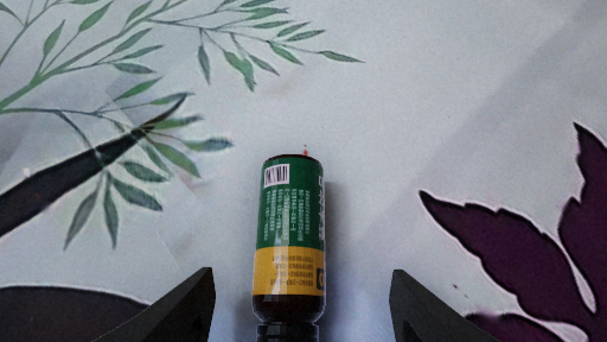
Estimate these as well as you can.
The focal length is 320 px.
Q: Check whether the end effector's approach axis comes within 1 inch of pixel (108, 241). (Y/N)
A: N
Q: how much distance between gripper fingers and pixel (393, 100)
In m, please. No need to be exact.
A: 0.10 metres
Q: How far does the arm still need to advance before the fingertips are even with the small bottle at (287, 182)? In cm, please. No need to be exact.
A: 2 centimetres
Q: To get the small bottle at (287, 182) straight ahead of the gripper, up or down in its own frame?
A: up
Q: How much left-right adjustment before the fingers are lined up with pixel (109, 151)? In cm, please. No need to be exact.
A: 9 centimetres left
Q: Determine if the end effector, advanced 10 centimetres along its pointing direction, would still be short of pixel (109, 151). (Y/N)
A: N
